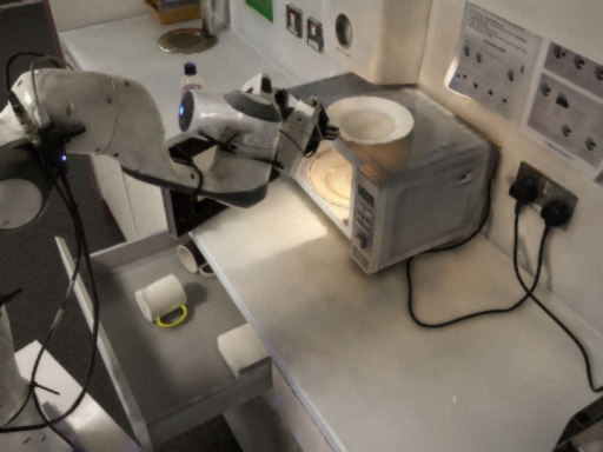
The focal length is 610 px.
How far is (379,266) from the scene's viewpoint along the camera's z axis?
131.2cm

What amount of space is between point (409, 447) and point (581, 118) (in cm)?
64.8

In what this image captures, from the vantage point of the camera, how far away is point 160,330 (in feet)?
4.833

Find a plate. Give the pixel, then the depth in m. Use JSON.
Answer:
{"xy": [364, 111], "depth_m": 1.330}

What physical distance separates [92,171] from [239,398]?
1.735 meters

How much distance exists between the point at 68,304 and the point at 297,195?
1.356 metres

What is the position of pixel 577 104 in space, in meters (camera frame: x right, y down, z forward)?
(0.487, -0.215, 1.081)

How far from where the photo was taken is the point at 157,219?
180.8cm

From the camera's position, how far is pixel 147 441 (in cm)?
118.9

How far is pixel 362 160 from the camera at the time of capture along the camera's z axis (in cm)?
123.5

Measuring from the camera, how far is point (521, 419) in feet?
3.522

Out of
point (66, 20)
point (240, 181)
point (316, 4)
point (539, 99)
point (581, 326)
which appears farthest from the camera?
point (66, 20)

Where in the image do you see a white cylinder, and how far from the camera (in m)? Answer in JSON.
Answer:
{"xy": [159, 293], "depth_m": 1.458}

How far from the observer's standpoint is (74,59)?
2.137 meters

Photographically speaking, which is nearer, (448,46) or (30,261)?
(448,46)

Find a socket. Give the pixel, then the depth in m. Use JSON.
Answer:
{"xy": [561, 193], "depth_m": 1.179}

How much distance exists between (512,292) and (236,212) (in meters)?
0.662

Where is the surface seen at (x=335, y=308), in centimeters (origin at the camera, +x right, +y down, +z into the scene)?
(6.9, 17.1, 126.4)

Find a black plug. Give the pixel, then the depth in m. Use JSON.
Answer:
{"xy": [528, 197], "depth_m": 1.230}

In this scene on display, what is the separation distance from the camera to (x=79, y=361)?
224.9 cm
